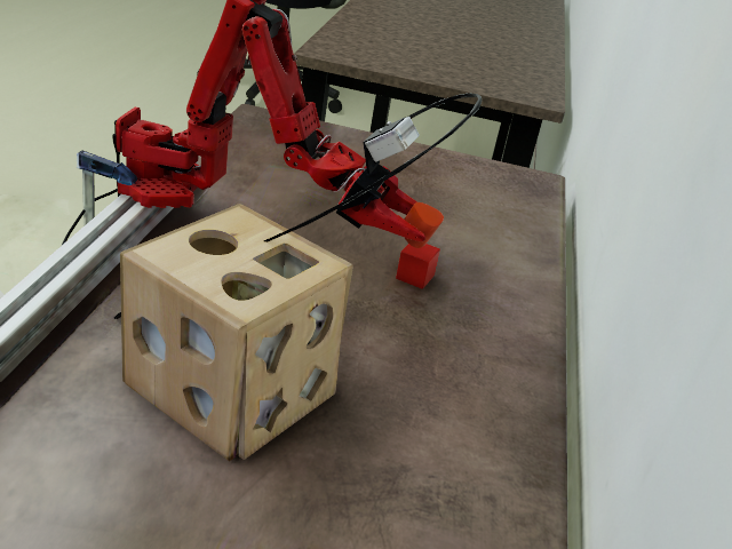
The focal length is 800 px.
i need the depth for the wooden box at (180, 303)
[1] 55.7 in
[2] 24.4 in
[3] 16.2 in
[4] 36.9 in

[2]

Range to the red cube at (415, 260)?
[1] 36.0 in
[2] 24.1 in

[1]

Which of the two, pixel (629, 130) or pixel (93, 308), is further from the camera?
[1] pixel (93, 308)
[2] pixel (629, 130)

[2]

